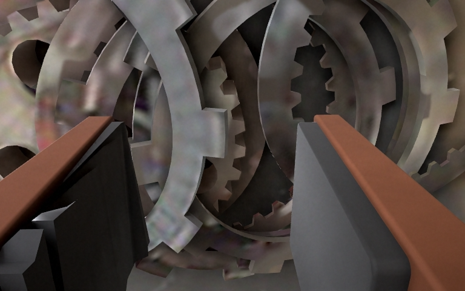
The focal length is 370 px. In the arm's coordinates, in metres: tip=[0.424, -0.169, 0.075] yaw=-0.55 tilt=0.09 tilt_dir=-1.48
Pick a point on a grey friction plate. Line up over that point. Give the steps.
Grey friction plate: pixel (180, 73)
Going straight down, the gripper lands at: (213, 117)
Gap right in the picture ≈ -0.008 m
Gap up in the picture ≈ 0.011 m
Picture right, in the arm's axes = (cos(yaw), sin(yaw)) = (cos(-0.55), sin(-0.55)) = (0.853, -0.523)
Picture up, in the arm's axes = (-sin(yaw), cos(yaw)) = (0.523, 0.853)
Move = gap right * picture right + gap up * picture up = -0.008 * (0.853, -0.523) + 0.011 * (0.523, 0.853) = (-0.001, 0.014) m
Goal = tip + move = (0.424, -0.169) + (-0.001, 0.014) = (0.423, -0.155) m
Length of the move = sqrt((-0.001)^2 + 0.014^2) = 0.014 m
Lined up to begin with (within 0.02 m)? 0.014 < 0.02, so yes
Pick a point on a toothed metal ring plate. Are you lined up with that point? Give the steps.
Toothed metal ring plate: pixel (272, 56)
Going straight down, the gripper lands at: (213, 117)
Gap right in the picture ≈ 0.018 m
Gap up in the picture ≈ 0.012 m
Picture right, in the arm's axes = (cos(yaw), sin(yaw)) = (cos(-0.55), sin(-0.55)) = (0.853, -0.523)
Picture up, in the arm's axes = (-sin(yaw), cos(yaw)) = (0.523, 0.853)
Move = gap right * picture right + gap up * picture up = 0.018 * (0.853, -0.523) + 0.012 * (0.523, 0.853) = (0.022, 0.001) m
Goal = tip + move = (0.424, -0.169) + (0.022, 0.001) = (0.446, -0.168) m
Length of the move = sqrt(0.022^2 + 0.001^2) = 0.022 m
Lined up (within 0.02 m)? 0.022 >= 0.02, so no
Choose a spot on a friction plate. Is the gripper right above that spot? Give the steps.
Friction plate: pixel (426, 41)
Going straight down, the gripper lands at: (213, 117)
Gap right in the picture ≈ 0.072 m
Gap up in the picture ≈ 0.013 m
Picture right, in the arm's axes = (cos(yaw), sin(yaw)) = (cos(-0.55), sin(-0.55)) = (0.853, -0.523)
Picture up, in the arm's axes = (-sin(yaw), cos(yaw)) = (0.523, 0.853)
Move = gap right * picture right + gap up * picture up = 0.072 * (0.853, -0.523) + 0.013 * (0.523, 0.853) = (0.068, -0.027) m
Goal = tip + move = (0.424, -0.169) + (0.068, -0.027) = (0.492, -0.196) m
Length of the move = sqrt(0.068^2 + (-0.027)^2) = 0.073 m
Lined up (within 0.02 m)? 0.073 >= 0.02, so no
